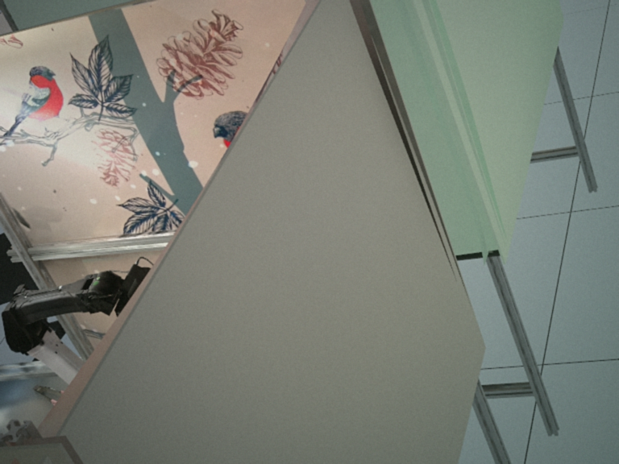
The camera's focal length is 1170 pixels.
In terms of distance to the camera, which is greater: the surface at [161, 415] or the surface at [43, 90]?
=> the surface at [43, 90]
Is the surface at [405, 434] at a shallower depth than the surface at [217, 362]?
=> no
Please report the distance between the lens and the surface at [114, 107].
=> 2.63m
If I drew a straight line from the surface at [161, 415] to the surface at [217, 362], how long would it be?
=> 0.16m
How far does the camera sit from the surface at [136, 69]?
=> 2.55m
